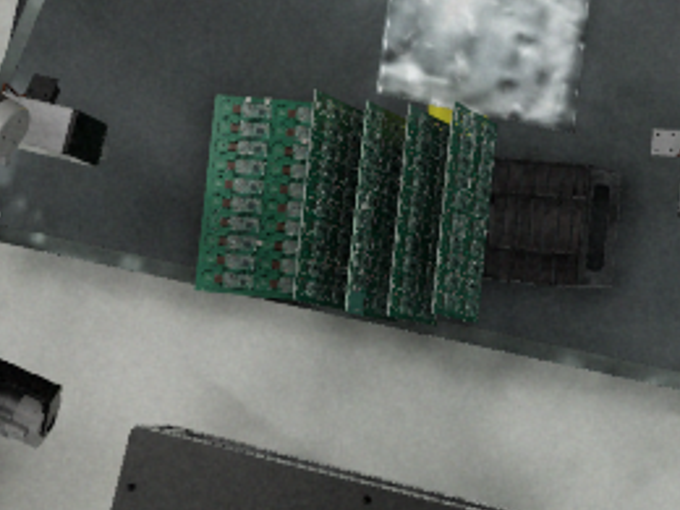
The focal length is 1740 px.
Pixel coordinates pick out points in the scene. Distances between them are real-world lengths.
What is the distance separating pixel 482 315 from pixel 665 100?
0.31 m

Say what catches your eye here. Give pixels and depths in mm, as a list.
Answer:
- black slotted rack (579, 275): 1879 mm

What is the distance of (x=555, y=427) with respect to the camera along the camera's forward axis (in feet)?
6.75

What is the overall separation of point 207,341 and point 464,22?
51.2 centimetres

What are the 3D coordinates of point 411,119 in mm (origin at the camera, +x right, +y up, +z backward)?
(75, 141, -1809)

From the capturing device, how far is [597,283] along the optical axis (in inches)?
73.81

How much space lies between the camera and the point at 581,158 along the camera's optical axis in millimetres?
1917

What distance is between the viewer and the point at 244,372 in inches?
84.12

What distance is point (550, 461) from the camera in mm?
2055

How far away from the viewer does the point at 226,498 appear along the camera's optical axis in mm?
1741

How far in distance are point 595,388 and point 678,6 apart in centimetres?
46.1

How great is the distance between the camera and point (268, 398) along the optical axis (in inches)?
83.78

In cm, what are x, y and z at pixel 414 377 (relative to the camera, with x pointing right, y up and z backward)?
(9.0, -14.8, -209.6)

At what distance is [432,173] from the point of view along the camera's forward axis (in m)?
1.87

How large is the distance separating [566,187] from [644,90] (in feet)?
0.45
